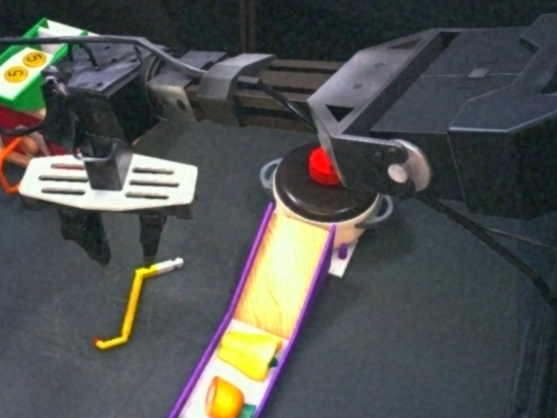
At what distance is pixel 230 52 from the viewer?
87.3cm

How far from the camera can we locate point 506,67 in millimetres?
279

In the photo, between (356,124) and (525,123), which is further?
(356,124)

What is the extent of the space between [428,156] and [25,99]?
21.16 inches

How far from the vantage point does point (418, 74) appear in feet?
1.07

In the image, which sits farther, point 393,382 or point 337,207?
point 337,207

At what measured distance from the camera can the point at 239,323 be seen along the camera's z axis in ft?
2.21

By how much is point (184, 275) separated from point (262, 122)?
387 millimetres

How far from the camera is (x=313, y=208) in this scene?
689mm

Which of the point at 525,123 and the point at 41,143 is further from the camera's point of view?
the point at 41,143

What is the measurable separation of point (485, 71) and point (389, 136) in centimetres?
5.2

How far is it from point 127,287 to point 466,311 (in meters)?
0.36

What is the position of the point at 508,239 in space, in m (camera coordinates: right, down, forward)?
(0.263, 0.035, 0.758)

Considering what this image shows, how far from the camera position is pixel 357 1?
0.74 meters

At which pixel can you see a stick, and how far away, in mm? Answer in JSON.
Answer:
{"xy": [131, 308], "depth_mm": 679}

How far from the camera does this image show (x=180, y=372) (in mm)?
644

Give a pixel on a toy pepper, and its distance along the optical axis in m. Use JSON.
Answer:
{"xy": [259, 350], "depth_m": 0.630}

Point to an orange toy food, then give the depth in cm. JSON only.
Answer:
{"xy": [226, 406], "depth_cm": 58.5}

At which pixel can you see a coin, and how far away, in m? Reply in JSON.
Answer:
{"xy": [15, 71], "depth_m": 0.706}

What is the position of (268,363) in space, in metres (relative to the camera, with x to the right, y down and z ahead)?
(-0.009, 0.147, 0.628)

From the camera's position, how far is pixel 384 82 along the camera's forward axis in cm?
31.0
